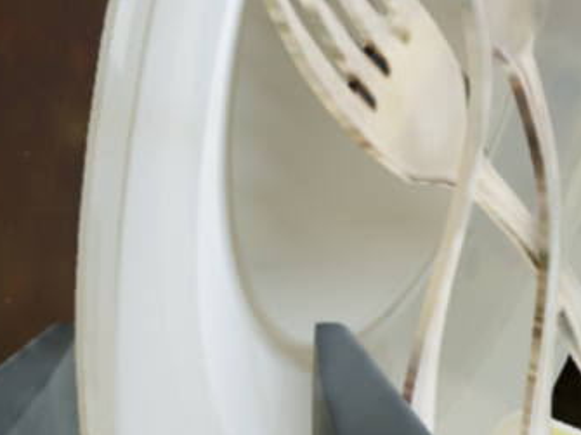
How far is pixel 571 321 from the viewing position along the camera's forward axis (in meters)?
0.233

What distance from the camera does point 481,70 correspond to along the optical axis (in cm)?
15.7

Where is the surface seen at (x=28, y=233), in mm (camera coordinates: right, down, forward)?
(-29, 2, 119)

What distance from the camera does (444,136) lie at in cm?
18.2

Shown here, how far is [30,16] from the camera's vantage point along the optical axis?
0.360 feet

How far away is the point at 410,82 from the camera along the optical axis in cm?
17.3

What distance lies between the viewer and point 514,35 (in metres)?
0.191

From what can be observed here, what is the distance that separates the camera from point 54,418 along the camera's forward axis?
0.294ft

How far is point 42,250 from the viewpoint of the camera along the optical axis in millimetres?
122

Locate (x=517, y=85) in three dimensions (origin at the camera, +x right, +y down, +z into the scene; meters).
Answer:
(0.040, -0.023, 0.191)
